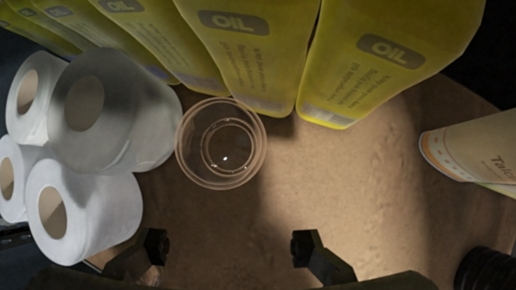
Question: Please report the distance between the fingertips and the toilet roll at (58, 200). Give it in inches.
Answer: 7.7 in.

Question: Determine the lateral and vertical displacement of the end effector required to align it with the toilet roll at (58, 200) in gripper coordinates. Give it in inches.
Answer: Left 7.4 in, down 0.9 in.

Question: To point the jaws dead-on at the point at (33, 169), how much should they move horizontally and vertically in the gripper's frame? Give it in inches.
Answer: Left 7.7 in, up 0.7 in.

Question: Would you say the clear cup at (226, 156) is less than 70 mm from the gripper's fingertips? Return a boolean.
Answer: True

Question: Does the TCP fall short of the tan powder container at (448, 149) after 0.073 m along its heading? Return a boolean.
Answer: False

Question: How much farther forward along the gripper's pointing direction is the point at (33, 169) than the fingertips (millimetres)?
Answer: 44 mm.

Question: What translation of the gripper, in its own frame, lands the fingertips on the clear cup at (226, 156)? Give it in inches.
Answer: Left 0.1 in, up 1.5 in, forward 1.4 in.

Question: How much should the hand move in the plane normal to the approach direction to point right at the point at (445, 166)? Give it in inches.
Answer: Right 8.8 in, up 0.5 in.

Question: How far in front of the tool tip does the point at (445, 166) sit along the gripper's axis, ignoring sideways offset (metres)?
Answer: 0.058 m.

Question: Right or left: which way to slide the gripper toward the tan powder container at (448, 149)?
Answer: Right.

